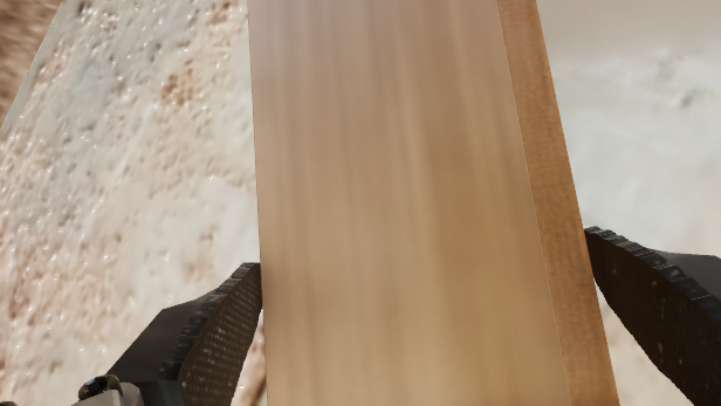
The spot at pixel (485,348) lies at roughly eleven centimetres from the camera.
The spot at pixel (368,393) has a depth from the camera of eleven centimetres.
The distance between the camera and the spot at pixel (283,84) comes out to fourteen centimetres.
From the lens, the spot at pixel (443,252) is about twelve centimetres away.
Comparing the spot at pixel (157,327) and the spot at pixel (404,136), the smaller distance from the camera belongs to the spot at pixel (157,327).
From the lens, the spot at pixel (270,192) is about thirteen centimetres away.
